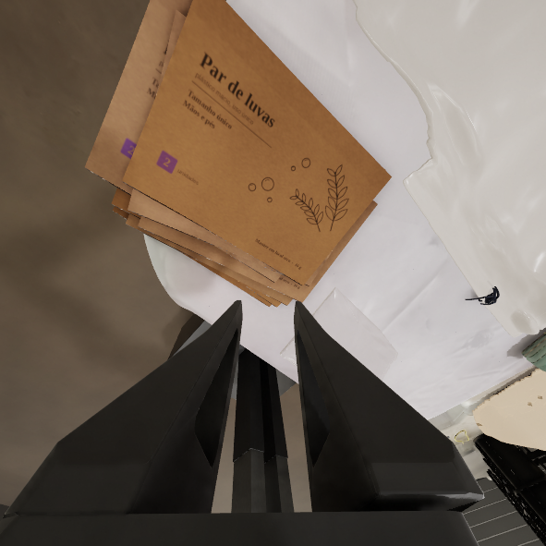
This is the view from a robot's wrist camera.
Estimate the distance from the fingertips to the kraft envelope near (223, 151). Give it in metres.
0.117 m.
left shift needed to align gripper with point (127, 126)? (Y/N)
Y.
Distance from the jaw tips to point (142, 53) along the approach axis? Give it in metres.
0.085 m.
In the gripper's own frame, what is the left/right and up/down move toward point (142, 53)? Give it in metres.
0.076 m to the left, then 0.130 m up.
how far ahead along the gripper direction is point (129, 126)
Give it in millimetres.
79 mm.
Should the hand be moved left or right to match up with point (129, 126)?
Left.
